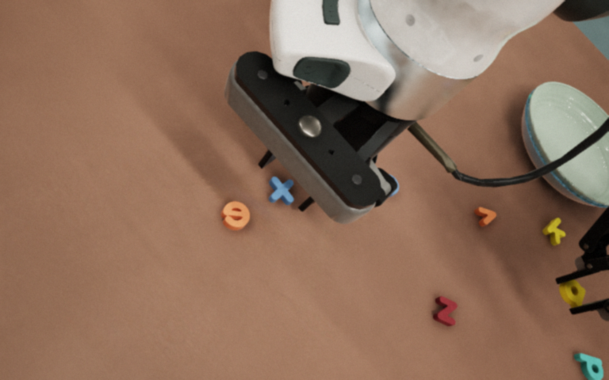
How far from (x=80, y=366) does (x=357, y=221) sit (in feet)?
0.932

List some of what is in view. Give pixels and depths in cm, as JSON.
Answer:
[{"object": "plate", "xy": [535, 153], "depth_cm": 63.5}, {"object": "dark red letter", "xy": [440, 315], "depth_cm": 49.2}, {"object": "yellow letter", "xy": [574, 298], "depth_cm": 49.3}]

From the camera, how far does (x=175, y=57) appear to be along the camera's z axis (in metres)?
0.502

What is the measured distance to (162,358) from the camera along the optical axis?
1.242 ft

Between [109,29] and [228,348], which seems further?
[109,29]

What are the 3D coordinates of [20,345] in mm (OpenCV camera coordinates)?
(-201, 110, 344)

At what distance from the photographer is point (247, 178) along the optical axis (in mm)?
477

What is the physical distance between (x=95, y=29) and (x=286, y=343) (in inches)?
13.80

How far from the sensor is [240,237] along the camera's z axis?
448mm

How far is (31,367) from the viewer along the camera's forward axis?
34.2 cm

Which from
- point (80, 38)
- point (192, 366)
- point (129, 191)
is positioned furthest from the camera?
point (80, 38)

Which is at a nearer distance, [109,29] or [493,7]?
[493,7]

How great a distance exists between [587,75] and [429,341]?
61.5cm

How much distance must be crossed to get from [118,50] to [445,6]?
35.1cm

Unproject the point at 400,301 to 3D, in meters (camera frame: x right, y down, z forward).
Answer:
(0.096, 0.112, 0.490)

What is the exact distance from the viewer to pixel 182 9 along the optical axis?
1.747 feet

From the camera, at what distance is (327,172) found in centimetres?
28.3

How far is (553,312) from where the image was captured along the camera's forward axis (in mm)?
571
